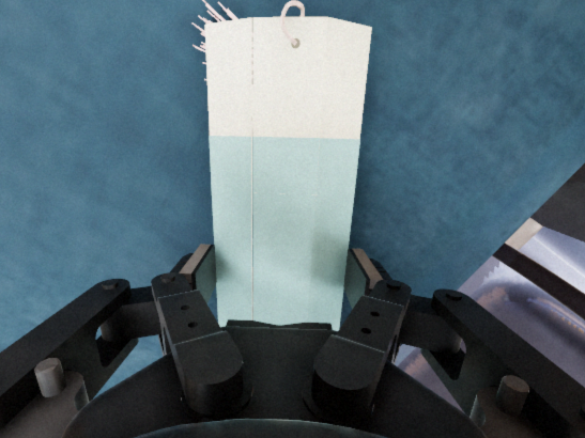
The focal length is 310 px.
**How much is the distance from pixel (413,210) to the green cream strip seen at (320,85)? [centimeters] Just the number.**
9.6

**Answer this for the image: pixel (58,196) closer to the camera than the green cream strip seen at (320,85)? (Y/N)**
N

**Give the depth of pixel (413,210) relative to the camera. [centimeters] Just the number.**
18.6

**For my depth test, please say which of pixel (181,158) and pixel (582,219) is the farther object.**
pixel (582,219)

